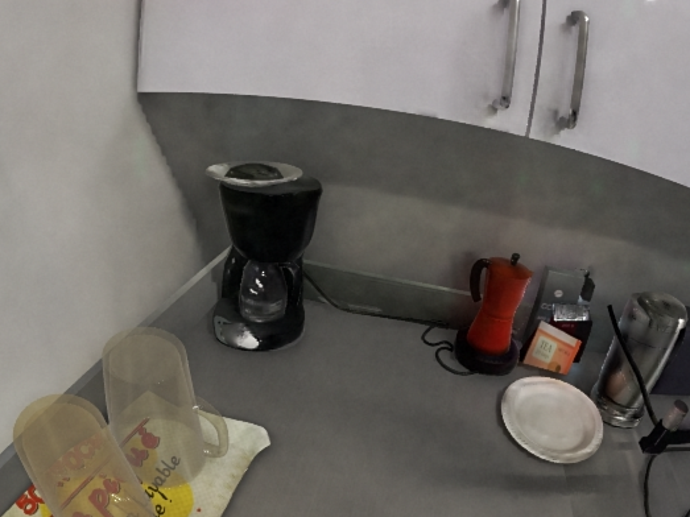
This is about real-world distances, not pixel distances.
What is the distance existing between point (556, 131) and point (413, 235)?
18.70 inches

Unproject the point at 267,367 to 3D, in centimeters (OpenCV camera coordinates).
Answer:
(-14.6, 20.9, 69.7)

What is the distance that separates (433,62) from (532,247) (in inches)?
21.87

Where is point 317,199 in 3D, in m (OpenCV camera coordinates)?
(-0.048, -0.102, 0.658)

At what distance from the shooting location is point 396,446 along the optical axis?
56.6 centimetres

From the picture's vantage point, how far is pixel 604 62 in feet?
1.068

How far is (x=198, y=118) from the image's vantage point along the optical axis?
646mm

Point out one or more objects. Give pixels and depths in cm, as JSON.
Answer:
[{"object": "white plate", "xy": [546, 401], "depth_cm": 67.4}, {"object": "black hot plate", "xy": [475, 362], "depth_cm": 73.7}, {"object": "red moka pot", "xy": [504, 305], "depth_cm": 69.8}, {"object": "orange tea box", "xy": [554, 342], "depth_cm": 75.9}]

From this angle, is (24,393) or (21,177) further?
(24,393)

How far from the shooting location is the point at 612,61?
0.322 m

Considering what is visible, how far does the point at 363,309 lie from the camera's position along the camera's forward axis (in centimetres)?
91.2

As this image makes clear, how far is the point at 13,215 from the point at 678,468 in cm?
115.8

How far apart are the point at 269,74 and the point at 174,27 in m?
0.160

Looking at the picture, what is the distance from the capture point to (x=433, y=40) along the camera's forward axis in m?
0.363

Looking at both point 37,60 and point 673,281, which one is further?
point 673,281

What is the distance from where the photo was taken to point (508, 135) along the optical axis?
0.700 metres

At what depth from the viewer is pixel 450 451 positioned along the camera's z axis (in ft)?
1.844

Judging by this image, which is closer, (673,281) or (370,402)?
(370,402)
